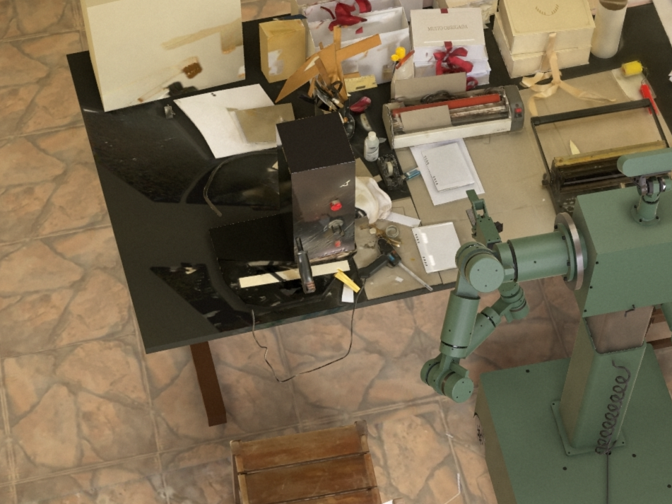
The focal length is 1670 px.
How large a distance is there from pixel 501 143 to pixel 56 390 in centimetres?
163.3

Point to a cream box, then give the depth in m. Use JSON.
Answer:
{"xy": [537, 11], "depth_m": 4.932}

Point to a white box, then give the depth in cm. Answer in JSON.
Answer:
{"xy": [465, 34], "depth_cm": 484.1}

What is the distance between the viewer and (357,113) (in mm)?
4933

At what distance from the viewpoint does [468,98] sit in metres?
4.846

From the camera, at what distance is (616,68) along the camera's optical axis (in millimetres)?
5012

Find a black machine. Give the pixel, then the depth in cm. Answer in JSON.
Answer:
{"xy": [302, 173], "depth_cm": 426.6}

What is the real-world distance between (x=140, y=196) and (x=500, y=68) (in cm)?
115.8

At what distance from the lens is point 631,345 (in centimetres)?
441.2

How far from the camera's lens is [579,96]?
16.269ft

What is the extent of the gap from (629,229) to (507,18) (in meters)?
1.165

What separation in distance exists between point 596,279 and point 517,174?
82.4 cm

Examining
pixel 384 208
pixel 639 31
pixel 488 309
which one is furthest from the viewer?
pixel 639 31

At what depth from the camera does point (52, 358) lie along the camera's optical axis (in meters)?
5.384

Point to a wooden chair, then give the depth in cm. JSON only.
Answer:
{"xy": [278, 455], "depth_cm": 470.2}

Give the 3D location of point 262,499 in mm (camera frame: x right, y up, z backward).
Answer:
(-204, -686, -4626)

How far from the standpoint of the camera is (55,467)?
516.6 centimetres

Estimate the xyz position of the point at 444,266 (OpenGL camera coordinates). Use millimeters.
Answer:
(302, -39, -4622)

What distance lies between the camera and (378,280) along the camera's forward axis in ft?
15.093

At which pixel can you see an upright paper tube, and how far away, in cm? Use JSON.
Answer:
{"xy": [600, 39], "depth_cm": 499.4}

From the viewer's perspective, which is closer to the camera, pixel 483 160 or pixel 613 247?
pixel 613 247

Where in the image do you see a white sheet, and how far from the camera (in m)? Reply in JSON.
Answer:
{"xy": [234, 133], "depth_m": 4.863}

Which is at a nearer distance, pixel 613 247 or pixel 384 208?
pixel 613 247
